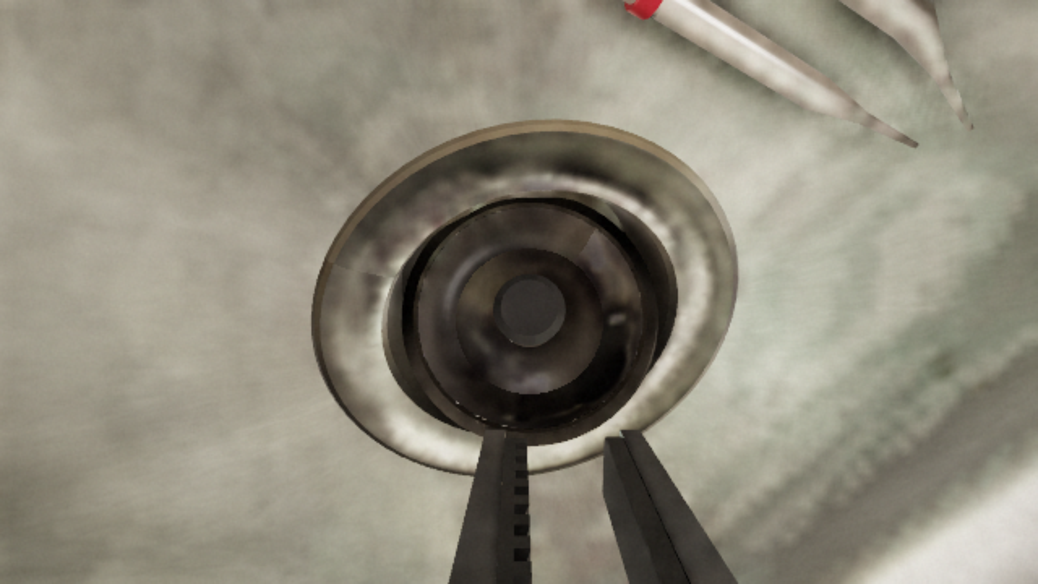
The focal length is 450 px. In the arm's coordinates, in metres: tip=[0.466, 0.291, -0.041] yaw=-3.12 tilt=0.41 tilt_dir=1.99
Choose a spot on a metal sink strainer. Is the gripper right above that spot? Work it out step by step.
Metal sink strainer: at (506, 291)
Going straight down, the gripper lands at: (527, 344)
Error right in the image ~ -0.004 m
Error up in the image ~ 0.012 m
Image right, in the arm's axes = (cos(yaw), sin(yaw)) = (cos(-3.12), sin(-3.12)) = (-1.000, -0.022)
Image up, in the arm's axes = (-sin(yaw), cos(yaw)) = (0.022, -1.000)
Move = error right * image right + error up * image up = -0.004 * (-1.000, -0.022) + 0.012 * (0.022, -1.000) = (0.004, -0.012) m
New position = tip + move = (0.466, 0.291) + (0.004, -0.012) = (0.470, 0.279) m
Distance to move = sqrt(0.004**2 + (-0.012)**2) = 0.013 m
Lined up (within 0.02 m)? 0.013 < 0.02, so yes
